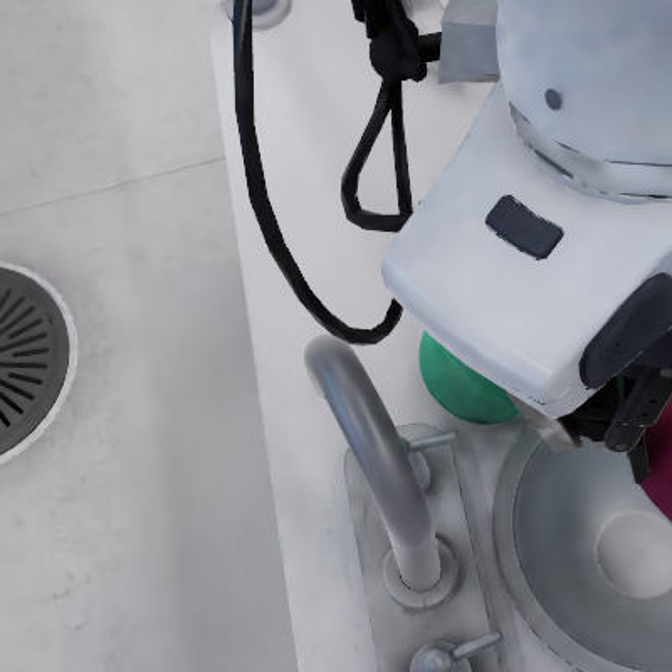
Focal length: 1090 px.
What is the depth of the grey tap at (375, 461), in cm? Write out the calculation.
True span ≈ 1.9 cm
Endpoints: (359, 469), (404, 448)
Apparent span = √((404 − 359)² + (469 − 448)²) = 50 px
Depth = focal length × true span / apparent span = 1090 × 1.9 / 50 = 41.4 cm
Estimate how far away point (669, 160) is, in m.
0.24
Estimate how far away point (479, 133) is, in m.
0.28
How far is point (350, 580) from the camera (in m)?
0.56
